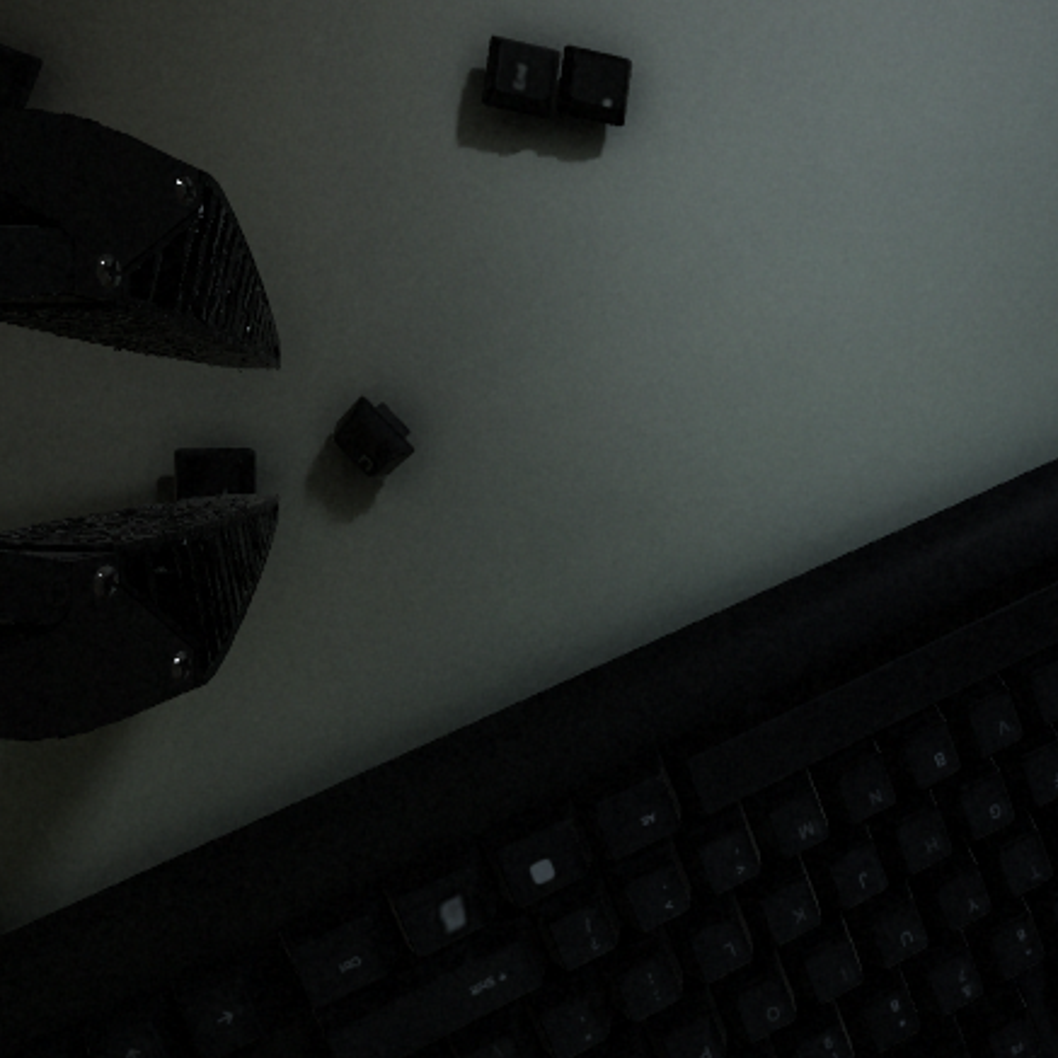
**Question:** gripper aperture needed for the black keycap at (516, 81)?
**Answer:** roughly 1.7 cm

